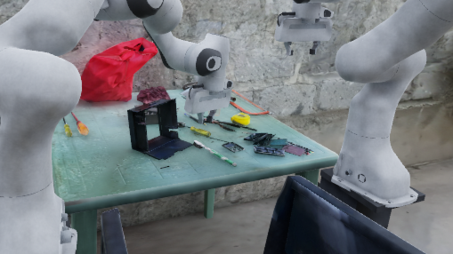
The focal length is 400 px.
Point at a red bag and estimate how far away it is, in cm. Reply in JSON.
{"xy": [120, 58], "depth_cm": 152.6}
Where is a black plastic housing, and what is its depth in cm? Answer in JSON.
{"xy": [160, 143], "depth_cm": 128.2}
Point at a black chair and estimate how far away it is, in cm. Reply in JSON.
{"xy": [329, 240], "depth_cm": 99.7}
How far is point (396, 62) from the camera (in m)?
0.931
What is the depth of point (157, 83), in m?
1.879
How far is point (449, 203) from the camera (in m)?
2.453
